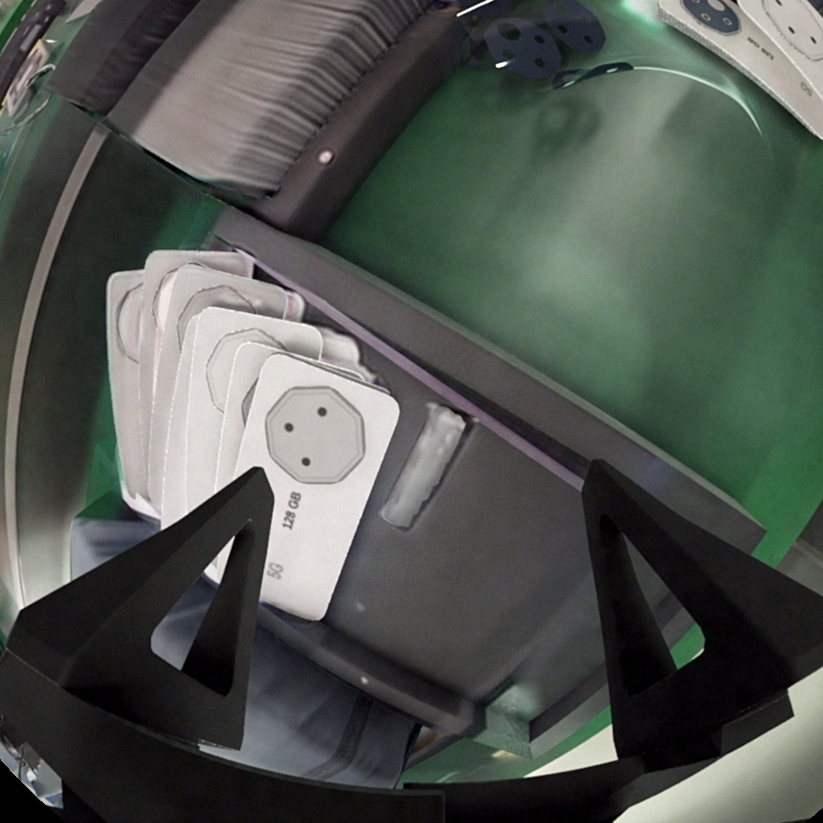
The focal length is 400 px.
<question>how far in front of the tool tip is the surface at column 390, row 430, along the approach
[mm] Reply in plain English.</question>
<answer>Projected onto the approach axis, the distance from the fingertips to the surface at column 390, row 430 comes to 84mm.</answer>
<question>Robot, is the surface at column 158, row 159 under 500mm from your finger tips?</question>
<answer>Yes</answer>
<question>Tell me how much farther the gripper must advance to line up with the surface at column 198, row 301. [mm] Reply in plain English.</question>
<answer>The surface at column 198, row 301 lies ahead of the gripper tips, along the gripper axis, by 119mm.</answer>
